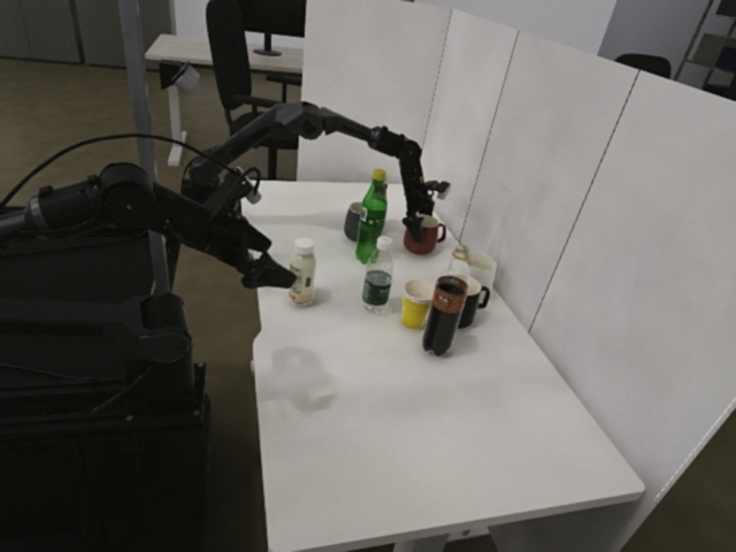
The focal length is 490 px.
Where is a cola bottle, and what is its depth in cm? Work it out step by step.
Location: (453, 291)
Edge pixels: (432, 296), (464, 304)
Span in the image = √((464 - 432)² + (304 - 296)²) = 33 px
Physical span ≈ 6.1 cm
Distance = focal length × physical span / span in the image = 490 × 6.1 / 33 = 90.6 cm
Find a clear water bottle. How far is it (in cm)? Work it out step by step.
Location: (374, 283)
Edge pixels: (364, 278), (391, 282)
Span in the image = √((391 - 364)² + (282 - 278)²) = 27 px
Physical span ≈ 5.8 cm
Distance = focal length × physical span / span in the image = 490 × 5.8 / 27 = 105.3 cm
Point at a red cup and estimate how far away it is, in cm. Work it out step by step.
Location: (429, 243)
Edge pixels: (411, 252), (436, 218)
Span in the image = √((436 - 411)² + (252 - 218)²) = 42 px
Physical span ≈ 11.7 cm
Distance = focal length × physical span / span in the image = 490 × 11.7 / 42 = 136.5 cm
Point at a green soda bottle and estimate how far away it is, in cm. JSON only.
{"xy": [376, 197], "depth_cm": 114.4}
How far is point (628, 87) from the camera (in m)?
0.814
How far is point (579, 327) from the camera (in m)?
0.937
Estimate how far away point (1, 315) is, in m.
0.588
